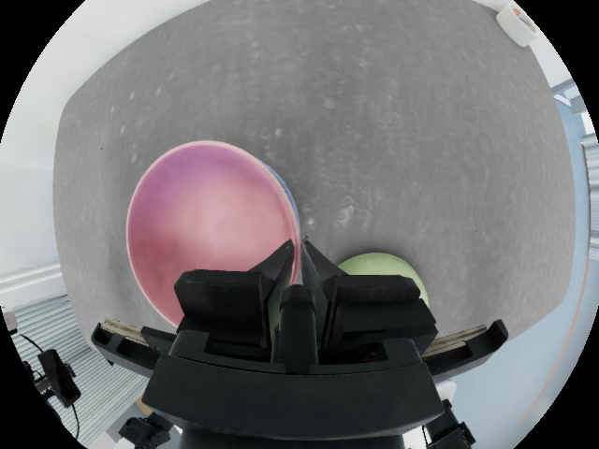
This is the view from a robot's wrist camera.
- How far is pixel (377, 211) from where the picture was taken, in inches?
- 9.6 inches
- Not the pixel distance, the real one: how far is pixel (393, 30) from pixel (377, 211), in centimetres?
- 29.9 centimetres
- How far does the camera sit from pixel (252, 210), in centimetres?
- 19.5 centimetres
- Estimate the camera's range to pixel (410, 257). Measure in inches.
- 9.6 inches
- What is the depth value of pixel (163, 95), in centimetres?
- 25.7 centimetres
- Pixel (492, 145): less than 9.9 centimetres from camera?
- No
